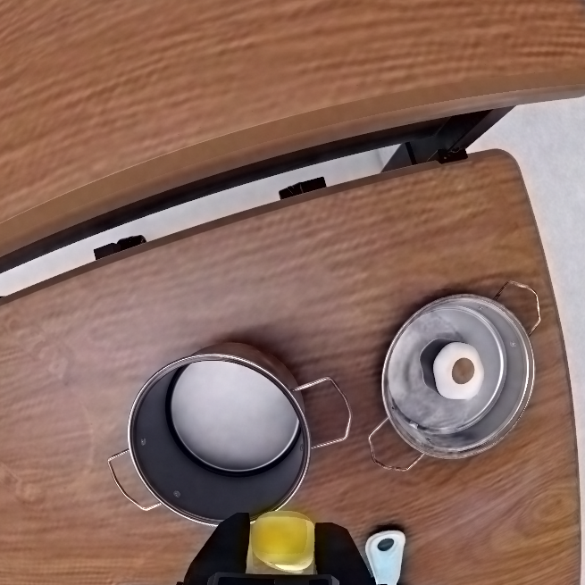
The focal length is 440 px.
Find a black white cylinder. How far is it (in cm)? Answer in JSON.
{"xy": [455, 369], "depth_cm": 24.0}
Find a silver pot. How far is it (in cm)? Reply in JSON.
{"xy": [402, 375], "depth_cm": 27.7}
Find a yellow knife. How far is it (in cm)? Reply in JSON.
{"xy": [290, 540], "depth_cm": 13.3}
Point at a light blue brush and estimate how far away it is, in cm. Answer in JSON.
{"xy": [380, 566], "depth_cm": 28.0}
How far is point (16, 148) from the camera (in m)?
0.146
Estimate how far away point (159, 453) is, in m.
0.242
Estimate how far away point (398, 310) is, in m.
0.277
